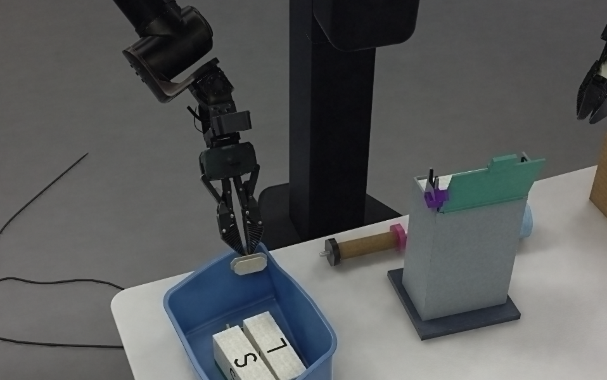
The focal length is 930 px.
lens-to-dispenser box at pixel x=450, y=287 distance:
1.49 metres
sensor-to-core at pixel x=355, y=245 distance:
1.63 metres
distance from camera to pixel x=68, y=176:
3.09 metres
